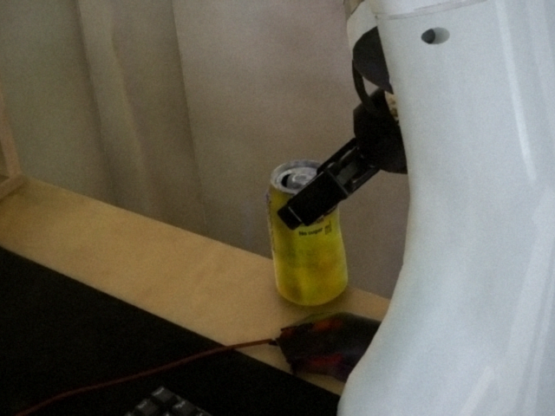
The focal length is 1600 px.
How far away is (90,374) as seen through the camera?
4.573 ft

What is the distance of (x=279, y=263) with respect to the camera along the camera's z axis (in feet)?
4.690

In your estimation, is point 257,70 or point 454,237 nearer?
point 454,237

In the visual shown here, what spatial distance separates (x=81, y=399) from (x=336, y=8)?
59.7 centimetres

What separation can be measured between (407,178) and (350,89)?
0.399ft

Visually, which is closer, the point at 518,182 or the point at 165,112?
the point at 518,182

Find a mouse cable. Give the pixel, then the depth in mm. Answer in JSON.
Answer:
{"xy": [146, 373], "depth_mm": 1385}

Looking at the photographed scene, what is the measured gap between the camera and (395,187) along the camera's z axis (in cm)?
184.8

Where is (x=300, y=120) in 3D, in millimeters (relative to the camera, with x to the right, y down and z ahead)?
(27, -103, 1886)

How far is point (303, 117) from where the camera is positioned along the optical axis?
187.9 centimetres

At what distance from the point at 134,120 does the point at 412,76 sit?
148.8 centimetres

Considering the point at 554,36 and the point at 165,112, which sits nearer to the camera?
the point at 554,36

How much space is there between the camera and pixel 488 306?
26.84 inches

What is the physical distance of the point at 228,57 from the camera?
190.5 centimetres

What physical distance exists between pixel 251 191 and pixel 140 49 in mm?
248

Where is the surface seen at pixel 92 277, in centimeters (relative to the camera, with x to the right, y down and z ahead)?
(-17.6, 6.6, 152.1)

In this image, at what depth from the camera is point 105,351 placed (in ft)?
4.656

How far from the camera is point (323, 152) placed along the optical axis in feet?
6.203
